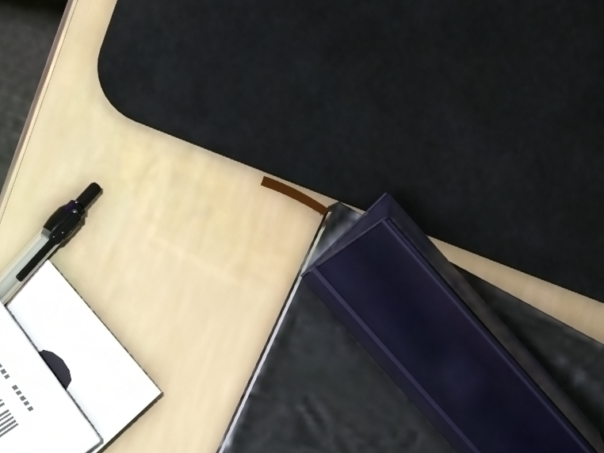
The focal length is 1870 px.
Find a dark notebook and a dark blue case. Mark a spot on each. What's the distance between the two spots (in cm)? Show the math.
Dark notebook: pixel (310, 381), depth ≈ 88.2 cm
Dark blue case: pixel (445, 346), depth ≈ 86.2 cm
Gap in the image plane ≈ 6.3 cm
Depth gap = 88.2 − 86.2 = 2.0 cm
Distance = √(gap in the image plane² + depth gap²) = √(6.3² + 2.0²) = 6.6 cm
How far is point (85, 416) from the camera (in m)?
0.85
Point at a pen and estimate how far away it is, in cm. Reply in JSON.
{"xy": [35, 250], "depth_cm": 85.7}
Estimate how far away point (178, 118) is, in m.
0.89
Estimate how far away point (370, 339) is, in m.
0.88
